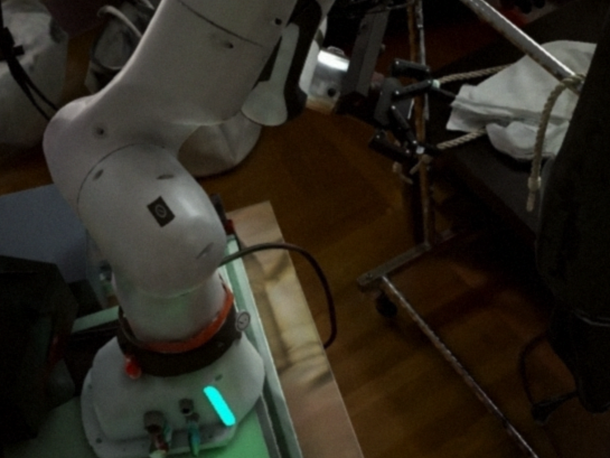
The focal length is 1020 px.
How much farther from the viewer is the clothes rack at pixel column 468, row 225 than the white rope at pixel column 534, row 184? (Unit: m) 0.71 m
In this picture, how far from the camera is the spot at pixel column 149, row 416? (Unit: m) 1.15 m
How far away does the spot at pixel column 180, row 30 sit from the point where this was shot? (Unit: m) 0.89 m
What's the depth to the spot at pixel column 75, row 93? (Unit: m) 2.93 m
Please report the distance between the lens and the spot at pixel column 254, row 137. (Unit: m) 2.67 m
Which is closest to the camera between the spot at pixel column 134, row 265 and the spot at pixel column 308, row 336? The spot at pixel column 134, row 265
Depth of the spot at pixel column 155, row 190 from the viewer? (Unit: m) 0.91 m
